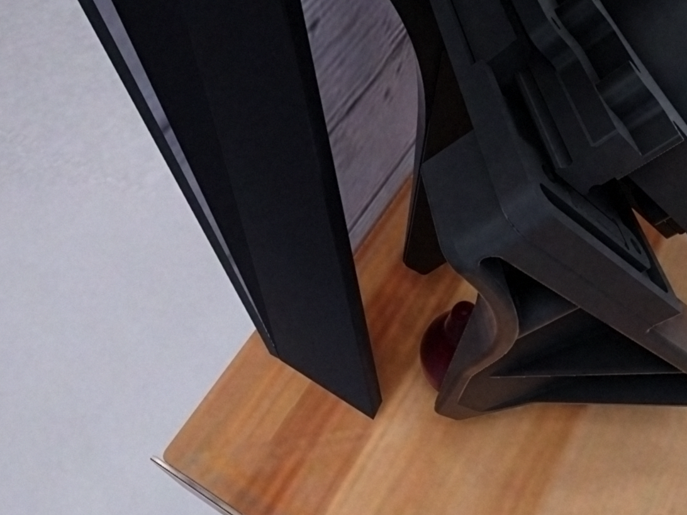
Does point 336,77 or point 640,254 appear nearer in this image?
point 640,254

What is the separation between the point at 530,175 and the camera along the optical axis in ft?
0.29

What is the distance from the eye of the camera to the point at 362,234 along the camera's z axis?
0.876 feet

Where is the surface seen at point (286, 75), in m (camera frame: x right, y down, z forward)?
(-0.010, -0.033, 0.115)

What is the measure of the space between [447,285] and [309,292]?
89 mm

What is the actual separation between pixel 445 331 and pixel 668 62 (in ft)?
0.37

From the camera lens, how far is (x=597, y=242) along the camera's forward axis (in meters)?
0.10

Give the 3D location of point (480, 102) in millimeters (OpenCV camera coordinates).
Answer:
(21, -24, 100)

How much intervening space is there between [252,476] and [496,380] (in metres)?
0.10

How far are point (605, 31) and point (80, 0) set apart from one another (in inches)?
3.83

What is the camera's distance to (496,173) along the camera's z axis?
0.09 meters

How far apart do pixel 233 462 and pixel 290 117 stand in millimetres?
144

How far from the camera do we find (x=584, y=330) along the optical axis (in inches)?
6.05

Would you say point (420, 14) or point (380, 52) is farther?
point (380, 52)

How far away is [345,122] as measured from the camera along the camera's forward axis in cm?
22.1

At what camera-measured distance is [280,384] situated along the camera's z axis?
239 mm

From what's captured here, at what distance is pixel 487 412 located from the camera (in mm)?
195

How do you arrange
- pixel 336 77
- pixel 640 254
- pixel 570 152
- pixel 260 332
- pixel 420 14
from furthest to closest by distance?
pixel 260 332 → pixel 336 77 → pixel 420 14 → pixel 640 254 → pixel 570 152

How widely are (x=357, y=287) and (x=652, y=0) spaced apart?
0.09 meters

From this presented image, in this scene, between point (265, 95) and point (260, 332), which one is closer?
point (265, 95)

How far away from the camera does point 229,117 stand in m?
0.14

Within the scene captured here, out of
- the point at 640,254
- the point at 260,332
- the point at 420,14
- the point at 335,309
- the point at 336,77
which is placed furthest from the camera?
the point at 260,332

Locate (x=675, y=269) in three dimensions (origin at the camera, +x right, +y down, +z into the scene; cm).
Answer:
(12.4, 0.4, 24.1)
